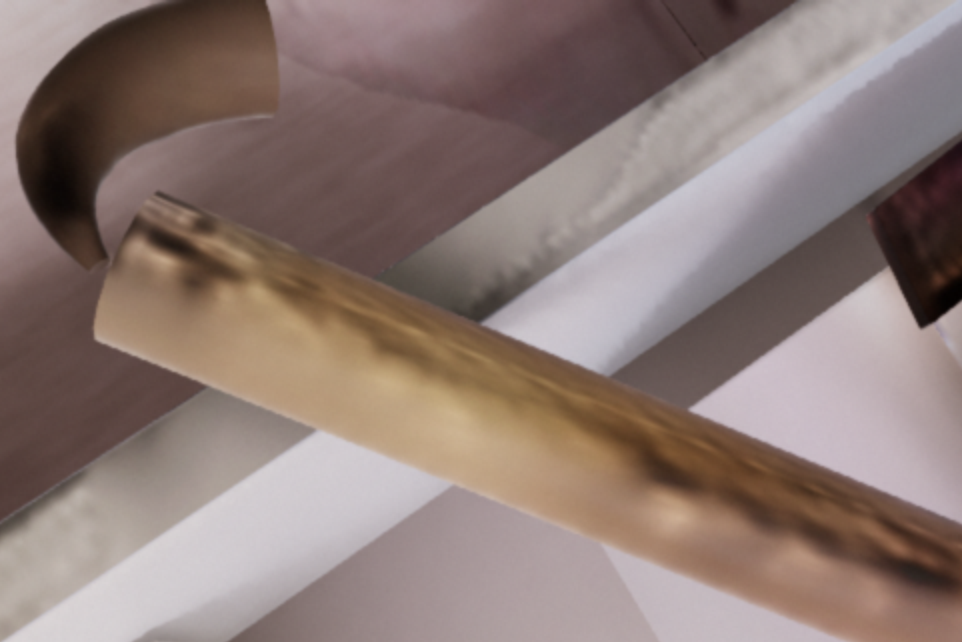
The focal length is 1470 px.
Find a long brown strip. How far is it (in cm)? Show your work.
Position in the image: (853, 535)
Opposite edges: (612, 547), (670, 404)
Size in pixels = sqrt((670 - 612)^2 + (547 - 404)^2) = 154 px
Physical size ≈ 2.7 cm
Depth = focal length * physical size / size in pixels = 1470 * 2.7 / 154 = 25.8 cm
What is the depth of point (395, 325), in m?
0.243
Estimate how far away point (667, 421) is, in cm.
24.8
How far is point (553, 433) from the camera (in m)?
0.242
